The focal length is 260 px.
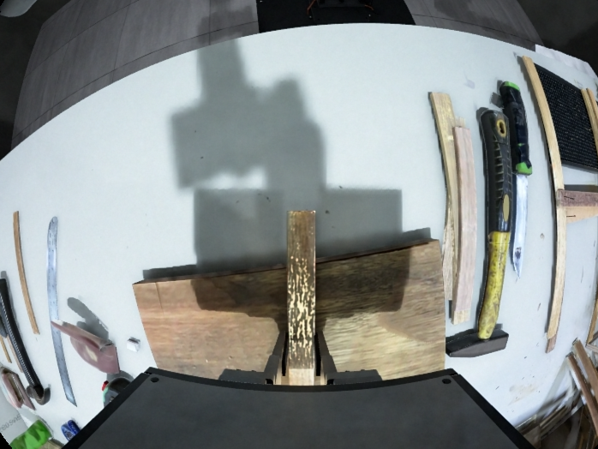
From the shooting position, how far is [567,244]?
0.703ft

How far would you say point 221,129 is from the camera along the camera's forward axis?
0.722 ft

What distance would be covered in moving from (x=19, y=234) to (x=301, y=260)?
445 mm

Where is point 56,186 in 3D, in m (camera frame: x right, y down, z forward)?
(-0.318, -0.048, 0.226)

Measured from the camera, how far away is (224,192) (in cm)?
22.1

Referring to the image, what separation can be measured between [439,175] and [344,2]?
0.675m

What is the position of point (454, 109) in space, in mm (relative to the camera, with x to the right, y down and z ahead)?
(164, -121, 215)

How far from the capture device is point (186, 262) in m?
0.224

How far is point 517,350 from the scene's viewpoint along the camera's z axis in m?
0.219

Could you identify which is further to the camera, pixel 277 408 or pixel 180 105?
pixel 180 105

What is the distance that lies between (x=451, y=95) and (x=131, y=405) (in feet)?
1.128

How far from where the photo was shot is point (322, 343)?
16.9 cm

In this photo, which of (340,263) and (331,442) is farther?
(340,263)

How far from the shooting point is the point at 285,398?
8.9 centimetres

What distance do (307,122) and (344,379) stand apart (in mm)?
202

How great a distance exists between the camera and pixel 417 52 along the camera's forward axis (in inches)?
8.43

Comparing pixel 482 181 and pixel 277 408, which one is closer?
pixel 277 408
